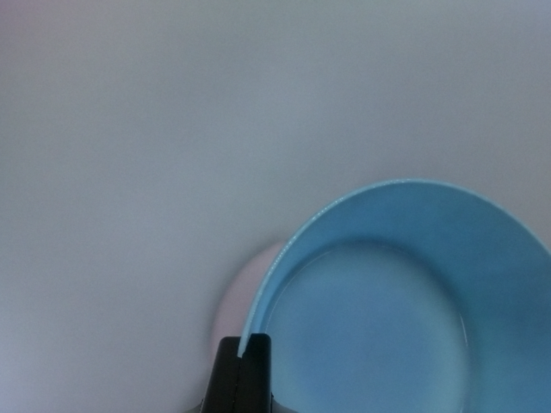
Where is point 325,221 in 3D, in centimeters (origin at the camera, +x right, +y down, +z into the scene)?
(1.5, 0.5, 10.9)

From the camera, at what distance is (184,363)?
6.88 inches

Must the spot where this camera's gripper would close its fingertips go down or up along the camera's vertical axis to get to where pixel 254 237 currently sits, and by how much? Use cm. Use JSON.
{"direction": "up", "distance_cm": 2.7}

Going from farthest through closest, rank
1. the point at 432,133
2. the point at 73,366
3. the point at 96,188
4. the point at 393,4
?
1. the point at 393,4
2. the point at 432,133
3. the point at 96,188
4. the point at 73,366

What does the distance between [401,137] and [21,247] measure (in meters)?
0.23

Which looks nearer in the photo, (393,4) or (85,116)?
(85,116)

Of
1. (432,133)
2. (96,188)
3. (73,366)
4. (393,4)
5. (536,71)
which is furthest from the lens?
(536,71)

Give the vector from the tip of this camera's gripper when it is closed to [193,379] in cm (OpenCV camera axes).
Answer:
(-3.2, 4.0, 7.5)

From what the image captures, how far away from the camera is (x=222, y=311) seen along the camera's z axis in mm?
176

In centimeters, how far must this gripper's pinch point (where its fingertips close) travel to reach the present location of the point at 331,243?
6.0

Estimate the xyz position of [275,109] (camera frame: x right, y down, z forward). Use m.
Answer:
(0.000, -0.060, 0.221)

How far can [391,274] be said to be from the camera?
0.15 meters

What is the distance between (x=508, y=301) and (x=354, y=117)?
14.1 cm

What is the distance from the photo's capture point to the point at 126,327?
0.565 feet

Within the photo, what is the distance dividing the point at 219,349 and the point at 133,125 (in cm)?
14.9

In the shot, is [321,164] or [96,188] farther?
[321,164]

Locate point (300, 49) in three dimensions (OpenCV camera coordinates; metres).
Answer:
(0.016, -0.104, 0.236)

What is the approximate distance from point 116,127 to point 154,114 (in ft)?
0.07

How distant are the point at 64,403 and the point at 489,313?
0.19 metres

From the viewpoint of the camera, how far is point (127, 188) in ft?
0.62

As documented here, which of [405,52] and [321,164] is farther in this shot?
[405,52]

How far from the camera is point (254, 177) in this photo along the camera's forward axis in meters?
0.21

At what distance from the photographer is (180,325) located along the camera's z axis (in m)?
0.18

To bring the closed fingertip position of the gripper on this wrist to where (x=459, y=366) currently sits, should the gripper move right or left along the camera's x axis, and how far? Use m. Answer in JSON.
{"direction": "right", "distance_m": 0.084}

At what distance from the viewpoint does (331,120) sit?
0.23 m

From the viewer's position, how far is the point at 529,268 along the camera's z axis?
0.12 meters

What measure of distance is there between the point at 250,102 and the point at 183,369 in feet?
0.50
